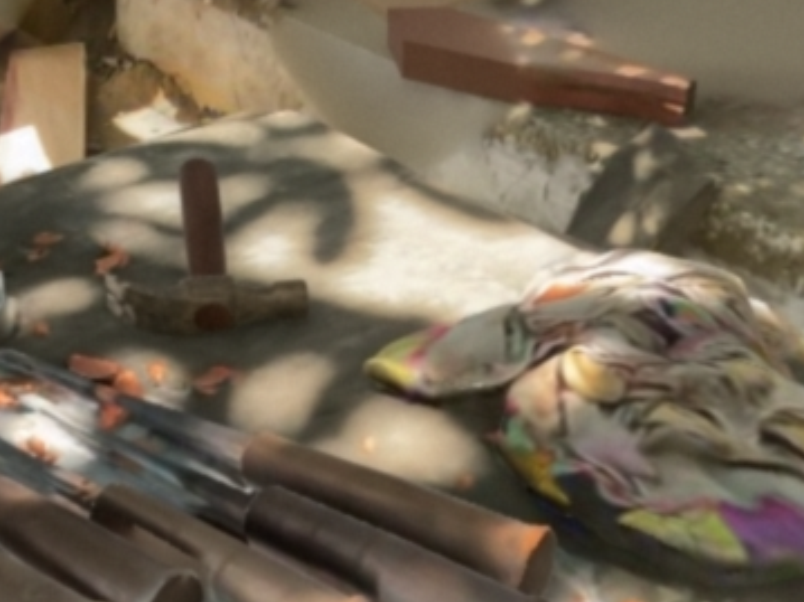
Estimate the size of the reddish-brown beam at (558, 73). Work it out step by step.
Physical size ≈ 58.7 cm
Edge pixels: (387, 33), (694, 106)
Apparent size = √((694 - 387)² + (106 - 33)²) = 316 px
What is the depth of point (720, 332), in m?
0.677
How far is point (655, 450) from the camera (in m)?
0.606
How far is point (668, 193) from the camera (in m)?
2.142
